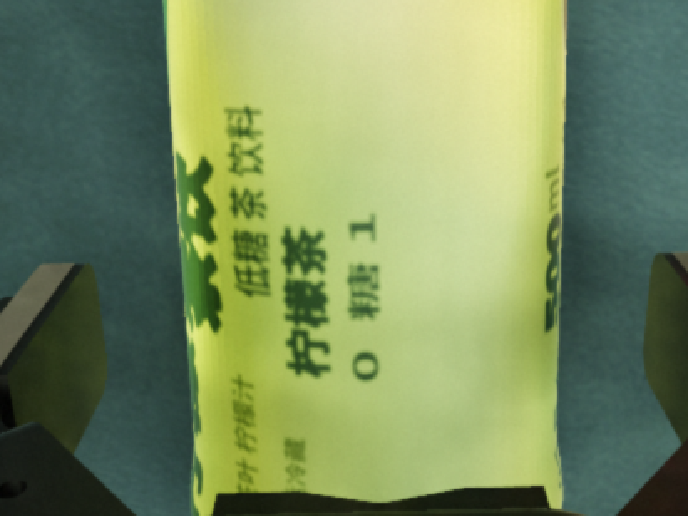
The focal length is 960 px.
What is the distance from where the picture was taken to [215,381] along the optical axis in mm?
138

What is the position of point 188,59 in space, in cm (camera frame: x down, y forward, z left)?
(-2.6, 12.8, 2.1)

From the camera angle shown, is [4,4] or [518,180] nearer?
[518,180]

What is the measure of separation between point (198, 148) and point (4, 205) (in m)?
0.070

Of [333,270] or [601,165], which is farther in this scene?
[601,165]

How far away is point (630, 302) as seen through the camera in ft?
0.611

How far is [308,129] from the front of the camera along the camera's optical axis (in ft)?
0.390

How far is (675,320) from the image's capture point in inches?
5.29

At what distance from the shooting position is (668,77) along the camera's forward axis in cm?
17.5

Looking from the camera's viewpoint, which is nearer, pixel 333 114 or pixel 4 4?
pixel 333 114

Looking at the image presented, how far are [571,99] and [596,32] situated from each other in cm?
1.3

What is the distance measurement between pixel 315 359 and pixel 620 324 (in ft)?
0.277

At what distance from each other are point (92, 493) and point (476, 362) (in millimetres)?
62

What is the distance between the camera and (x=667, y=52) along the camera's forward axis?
6.85 inches

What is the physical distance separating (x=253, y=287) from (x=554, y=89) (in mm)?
49

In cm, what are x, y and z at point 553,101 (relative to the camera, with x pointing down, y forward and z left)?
(-2.2, 13.1, -2.9)

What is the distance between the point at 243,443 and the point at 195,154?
0.041 m

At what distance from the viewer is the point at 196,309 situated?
139 mm

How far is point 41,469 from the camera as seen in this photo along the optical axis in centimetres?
8.4

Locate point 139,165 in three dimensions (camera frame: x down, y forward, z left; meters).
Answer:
(-0.017, 0.181, 0.038)

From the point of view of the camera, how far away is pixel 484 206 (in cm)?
12.4
